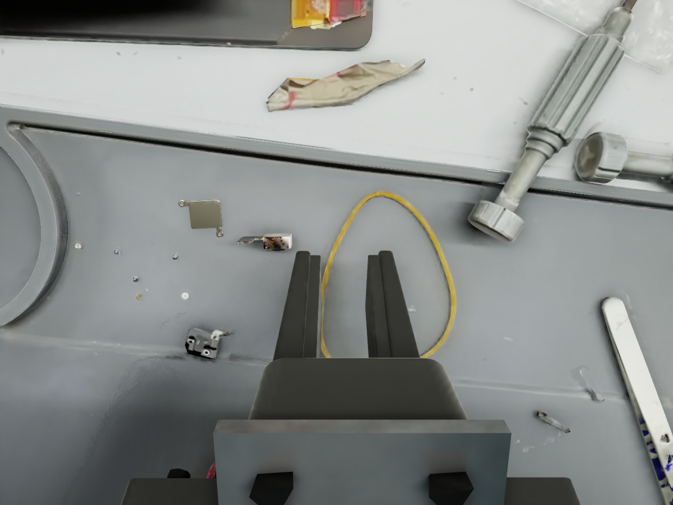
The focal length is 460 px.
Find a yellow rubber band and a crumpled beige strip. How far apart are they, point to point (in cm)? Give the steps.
Yellow rubber band: pixel (400, 199), depth ~ 17.0 cm
Crumpled beige strip: pixel (299, 97), depth ~ 16.4 cm
Difference across the image ~ 5.1 cm
Depth difference = 17.0 - 16.4 = 0.6 cm
Total distance = sqrt(difference across the image**2 + depth difference**2) = sqrt(5.1**2 + 0.6**2) = 5.1 cm
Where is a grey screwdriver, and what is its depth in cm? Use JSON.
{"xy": [605, 155], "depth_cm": 15.8}
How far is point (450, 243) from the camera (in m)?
0.177
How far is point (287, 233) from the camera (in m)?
0.170
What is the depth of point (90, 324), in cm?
17.5
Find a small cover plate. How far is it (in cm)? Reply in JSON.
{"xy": [208, 218], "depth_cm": 16.9}
